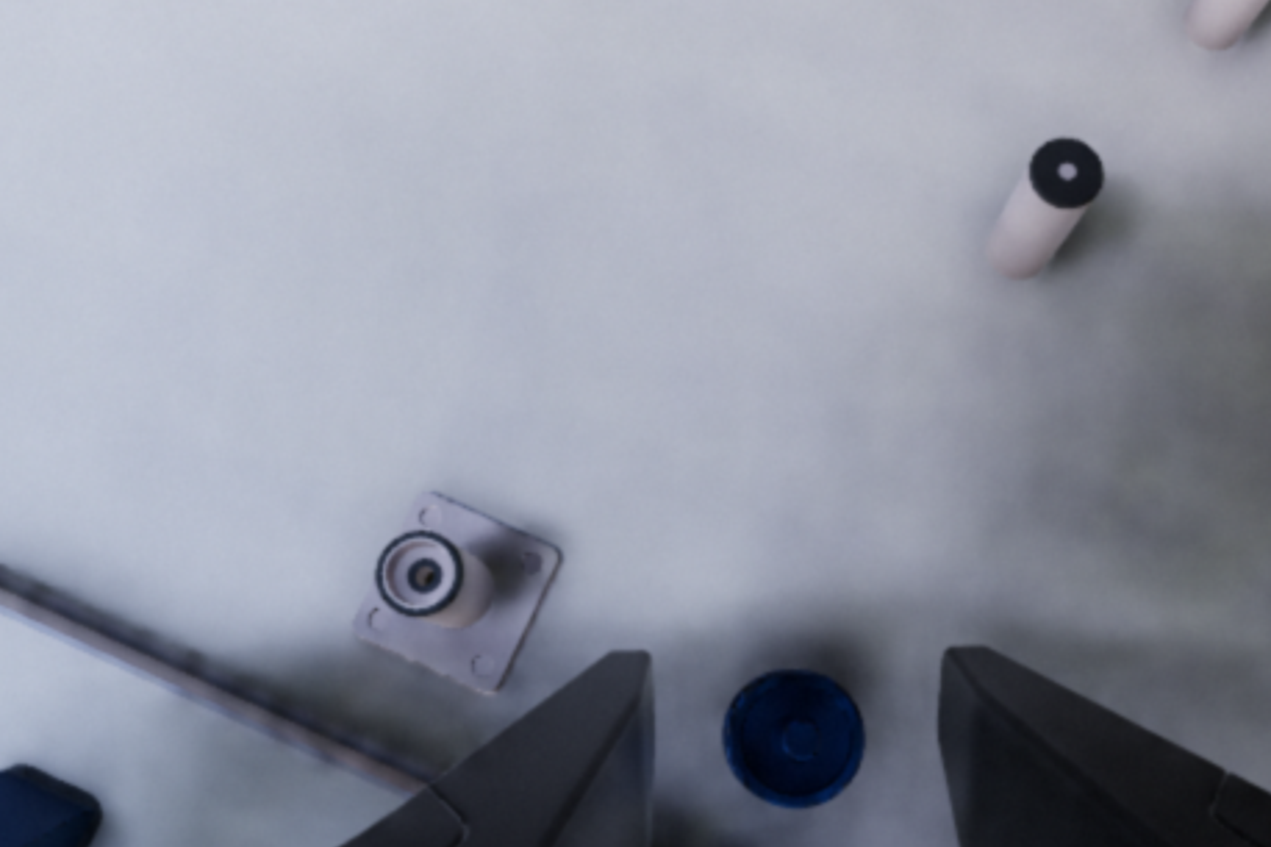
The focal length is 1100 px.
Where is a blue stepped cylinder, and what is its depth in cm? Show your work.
Position in the image: (808, 765)
Opposite edges: (721, 738), (865, 738)
Span in the image = 865 − 721 = 144 px
Real span ≈ 1.4 cm
Distance = focal length × real span ÷ span in the image = 1100 × 1.4 ÷ 144 = 10.7 cm
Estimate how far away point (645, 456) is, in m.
0.125
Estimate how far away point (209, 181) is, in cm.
12.8
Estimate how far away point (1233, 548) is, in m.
0.126
